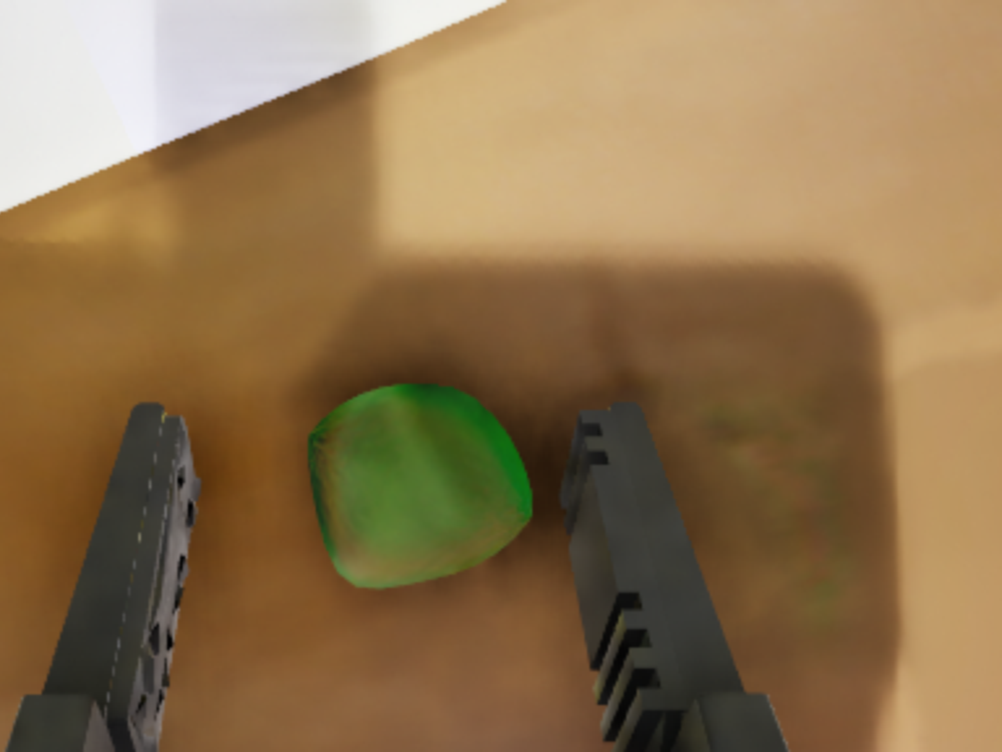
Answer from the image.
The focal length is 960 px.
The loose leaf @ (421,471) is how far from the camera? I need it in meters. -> Roughly 0.122 m.
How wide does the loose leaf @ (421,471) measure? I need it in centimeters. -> Roughly 2.8 cm.
